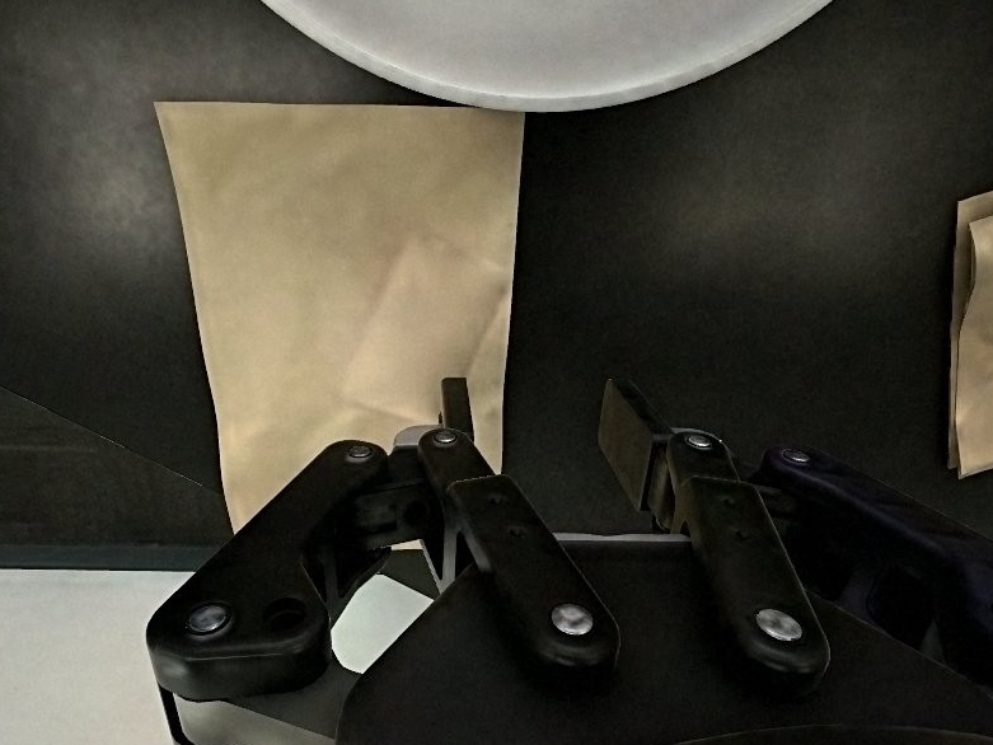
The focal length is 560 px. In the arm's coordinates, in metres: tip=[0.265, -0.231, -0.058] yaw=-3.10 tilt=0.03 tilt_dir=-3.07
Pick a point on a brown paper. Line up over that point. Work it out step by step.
Brown paper: pixel (978, 204)
Where the gripper would land: (515, 364)
Error right in the image ≈ 0.146 m
Error up in the image ≈ 0.056 m
Image right, in the arm's axes = (cos(yaw), sin(yaw)) = (cos(-3.10), sin(-3.10)) = (-0.999, -0.042)
Image up, in the arm's axes = (-sin(yaw), cos(yaw)) = (0.042, -0.999)
Move = error right × image right + error up × image up = 0.146 × (-0.999, -0.042) + 0.056 × (0.042, -0.999) = (-0.144, -0.062) m
Target = tip + move = (0.265, -0.231) + (-0.144, -0.062) = (0.121, -0.293) m
Length of the move = √((-0.144)² + (-0.062)²) = 0.157 m
Already lined up (within 0.02 m)? 0.157 ≥ 0.02, so no
